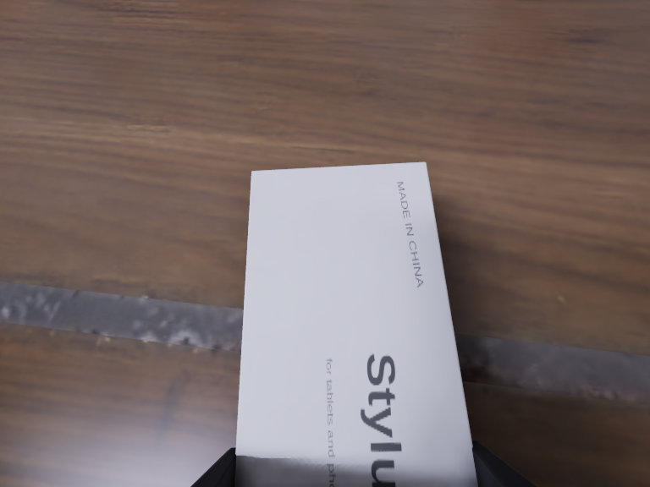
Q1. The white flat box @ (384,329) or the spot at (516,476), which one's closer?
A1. spot at (516,476)

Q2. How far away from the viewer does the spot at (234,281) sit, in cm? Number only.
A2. 16.2

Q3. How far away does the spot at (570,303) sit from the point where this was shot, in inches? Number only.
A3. 5.9

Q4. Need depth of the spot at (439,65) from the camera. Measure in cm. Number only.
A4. 20.1

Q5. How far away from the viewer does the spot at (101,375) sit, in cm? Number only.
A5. 15.0

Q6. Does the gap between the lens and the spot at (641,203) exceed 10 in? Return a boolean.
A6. False

